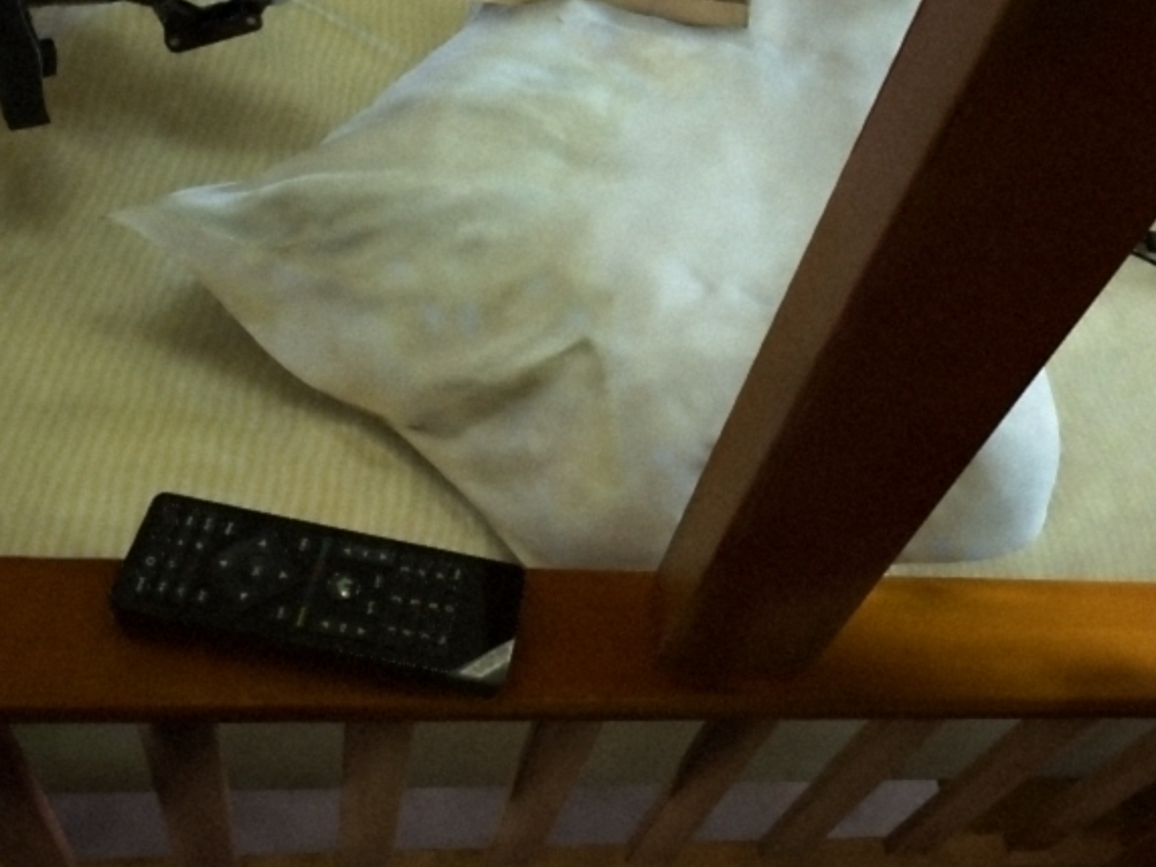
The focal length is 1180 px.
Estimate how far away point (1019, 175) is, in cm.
29.1
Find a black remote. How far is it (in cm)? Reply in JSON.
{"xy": [438, 614], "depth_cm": 48.2}
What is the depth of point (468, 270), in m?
0.58
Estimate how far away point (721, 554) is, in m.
0.43
